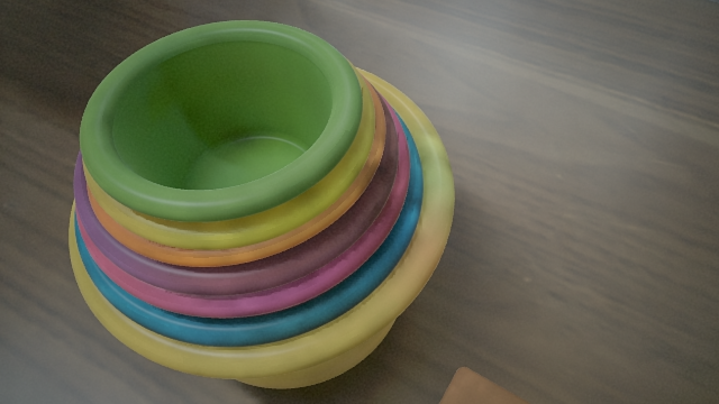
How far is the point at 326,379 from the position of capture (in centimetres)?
14.7

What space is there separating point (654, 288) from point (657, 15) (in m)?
0.122

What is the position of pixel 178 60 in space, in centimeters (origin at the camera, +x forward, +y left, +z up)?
(11.7, 3.7, 2.9)

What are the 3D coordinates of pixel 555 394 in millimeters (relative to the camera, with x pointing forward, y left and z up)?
(145, -50, -49)

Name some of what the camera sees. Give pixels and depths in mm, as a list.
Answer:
- green stacking cup (166,111): 120 mm
- orange stacking cup (203,259): 95 mm

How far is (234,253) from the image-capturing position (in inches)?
3.71

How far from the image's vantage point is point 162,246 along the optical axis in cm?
9.6

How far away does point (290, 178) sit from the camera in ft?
0.300

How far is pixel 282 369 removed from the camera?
0.347 feet

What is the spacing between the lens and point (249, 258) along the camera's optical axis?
0.095 meters

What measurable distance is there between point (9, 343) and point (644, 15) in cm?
24.7

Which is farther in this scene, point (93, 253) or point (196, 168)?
point (196, 168)

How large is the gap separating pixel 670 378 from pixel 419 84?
123mm

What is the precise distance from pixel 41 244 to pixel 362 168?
129 millimetres

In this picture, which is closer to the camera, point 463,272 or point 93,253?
point 93,253

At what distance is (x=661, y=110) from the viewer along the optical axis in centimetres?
19.6

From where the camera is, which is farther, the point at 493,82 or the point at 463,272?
the point at 493,82

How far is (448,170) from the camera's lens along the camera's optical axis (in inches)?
5.06
